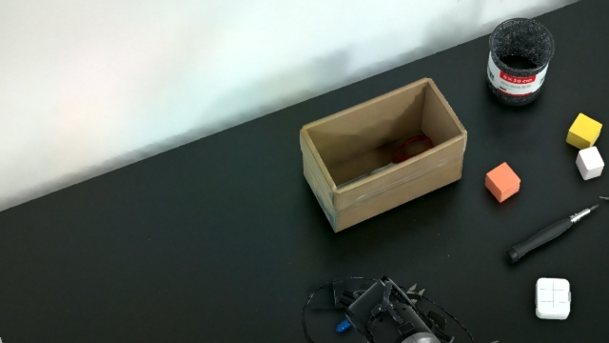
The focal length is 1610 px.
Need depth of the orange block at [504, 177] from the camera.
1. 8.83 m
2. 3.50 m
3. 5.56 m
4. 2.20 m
4
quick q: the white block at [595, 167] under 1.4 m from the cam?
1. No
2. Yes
1
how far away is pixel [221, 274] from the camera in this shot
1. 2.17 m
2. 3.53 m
1
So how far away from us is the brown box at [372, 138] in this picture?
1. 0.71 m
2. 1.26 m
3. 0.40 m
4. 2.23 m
4
